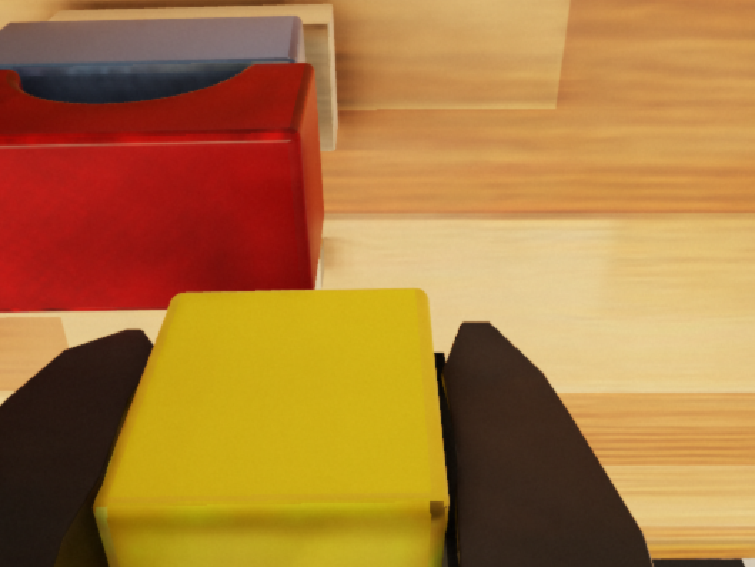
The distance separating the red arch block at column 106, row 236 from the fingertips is 4.2 centimetres.
